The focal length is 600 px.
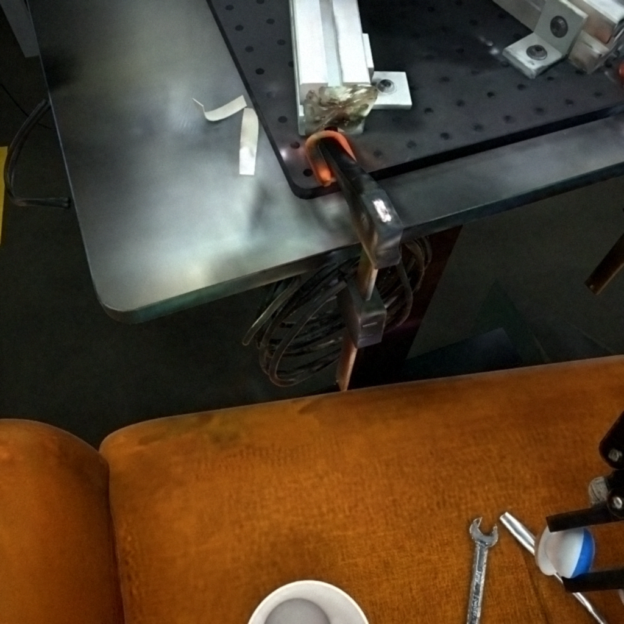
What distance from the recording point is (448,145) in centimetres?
41.8

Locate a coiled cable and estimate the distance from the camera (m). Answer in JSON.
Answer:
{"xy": [391, 326], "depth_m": 0.576}

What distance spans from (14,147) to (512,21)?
1.446ft

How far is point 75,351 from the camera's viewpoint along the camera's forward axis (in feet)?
3.793

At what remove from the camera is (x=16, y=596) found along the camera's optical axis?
0.479 meters

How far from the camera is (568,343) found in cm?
119.4

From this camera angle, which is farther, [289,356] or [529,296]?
[529,296]

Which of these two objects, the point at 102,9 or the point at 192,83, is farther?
the point at 102,9

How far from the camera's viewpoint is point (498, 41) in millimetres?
471

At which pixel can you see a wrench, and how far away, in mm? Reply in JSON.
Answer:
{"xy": [479, 568], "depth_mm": 586}

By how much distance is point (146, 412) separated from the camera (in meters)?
1.104

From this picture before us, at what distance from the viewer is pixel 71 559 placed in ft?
1.778

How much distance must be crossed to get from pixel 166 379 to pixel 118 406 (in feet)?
0.319

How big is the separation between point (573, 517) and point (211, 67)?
392 mm

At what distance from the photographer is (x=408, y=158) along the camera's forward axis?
41.1cm

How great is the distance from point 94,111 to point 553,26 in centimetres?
34.3

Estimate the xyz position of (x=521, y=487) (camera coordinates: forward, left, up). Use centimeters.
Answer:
(62.8, -21.8, -18.3)

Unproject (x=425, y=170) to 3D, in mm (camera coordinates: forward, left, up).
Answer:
(423, -79, 99)

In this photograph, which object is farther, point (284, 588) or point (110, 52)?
point (110, 52)
